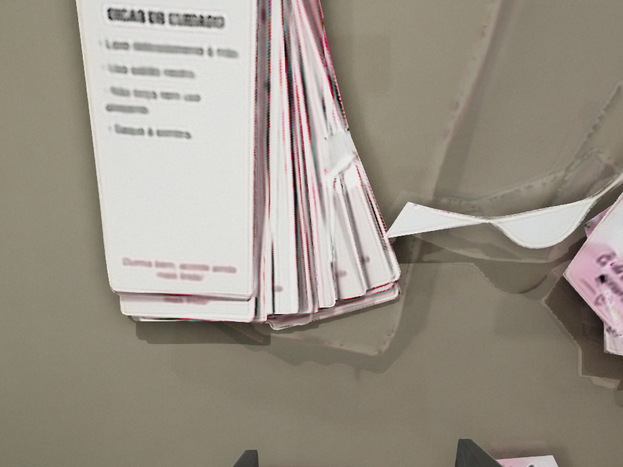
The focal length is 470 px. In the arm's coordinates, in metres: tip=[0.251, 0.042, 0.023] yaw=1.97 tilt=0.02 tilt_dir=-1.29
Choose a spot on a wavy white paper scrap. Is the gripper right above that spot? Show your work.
Wavy white paper scrap: pixel (534, 229)
Going straight down, the gripper lands at: (351, 356)
Offset right in the picture: about 0.049 m
Offset up in the picture: about 0.050 m
Picture right, in the arm's axes = (cos(yaw), sin(yaw)) = (cos(1.97), sin(1.97)) = (-0.389, 0.921)
Picture up, in the arm's axes = (-sin(yaw), cos(yaw)) = (-0.921, -0.389)
Move = offset right * picture right + offset up * picture up = 0.049 * (-0.389, 0.921) + 0.050 * (-0.921, -0.389) = (-0.065, 0.026) m
New position = tip + move = (0.251, 0.042) + (-0.065, 0.026) = (0.186, 0.068) m
Distance to move = sqrt((-0.065)^2 + 0.026^2) = 0.070 m
Lined up (within 0.02 m)? 0.070 >= 0.02, so no
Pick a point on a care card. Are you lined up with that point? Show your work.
Care card: pixel (161, 237)
Going straight down, the gripper lands at: (351, 356)
Offset right in the picture: about -0.055 m
Offset up in the picture: about 0.046 m
Picture right, in the arm's axes = (cos(yaw), sin(yaw)) = (cos(1.97), sin(1.97)) = (-0.389, 0.921)
Picture up, in the arm's axes = (-sin(yaw), cos(yaw)) = (-0.921, -0.389)
Move = offset right * picture right + offset up * picture up = -0.055 * (-0.389, 0.921) + 0.046 * (-0.921, -0.389) = (-0.021, -0.069) m
New position = tip + move = (0.251, 0.042) + (-0.021, -0.069) = (0.230, -0.027) m
Distance to move = sqrt((-0.021)^2 + (-0.069)^2) = 0.072 m
Lined up (within 0.02 m)? 0.072 >= 0.02, so no
